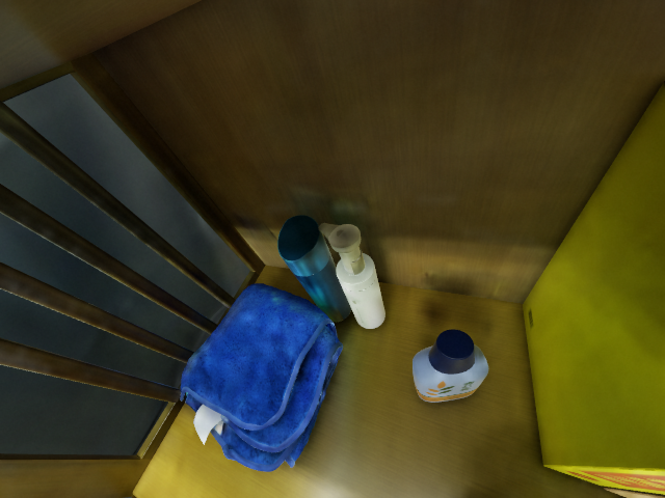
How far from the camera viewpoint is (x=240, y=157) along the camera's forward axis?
0.285 metres

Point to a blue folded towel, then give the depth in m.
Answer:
[264, 397], 0.288 m

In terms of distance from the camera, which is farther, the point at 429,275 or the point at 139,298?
the point at 139,298

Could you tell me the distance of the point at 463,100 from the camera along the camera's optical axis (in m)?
0.171

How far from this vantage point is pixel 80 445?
0.779 meters

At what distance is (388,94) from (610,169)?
0.165 m

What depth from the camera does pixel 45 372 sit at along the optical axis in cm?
23.1

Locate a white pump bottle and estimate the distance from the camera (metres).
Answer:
(367, 315), 0.325 metres

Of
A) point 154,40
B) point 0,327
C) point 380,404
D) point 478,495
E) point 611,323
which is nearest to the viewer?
point 611,323

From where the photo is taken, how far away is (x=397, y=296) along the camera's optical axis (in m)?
0.382

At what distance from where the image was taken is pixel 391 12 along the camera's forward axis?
5.84 inches

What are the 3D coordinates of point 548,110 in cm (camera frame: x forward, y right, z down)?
(16.0, 14.1, -9.0)

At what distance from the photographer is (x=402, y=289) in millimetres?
386

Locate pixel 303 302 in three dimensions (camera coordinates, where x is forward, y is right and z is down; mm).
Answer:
(336, -39, 73)

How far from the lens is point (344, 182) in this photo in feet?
0.864

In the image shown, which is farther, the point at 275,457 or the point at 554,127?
the point at 275,457

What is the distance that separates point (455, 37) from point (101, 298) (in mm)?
1067

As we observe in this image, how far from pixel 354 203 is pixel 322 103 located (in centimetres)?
11.1

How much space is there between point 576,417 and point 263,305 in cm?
32.4
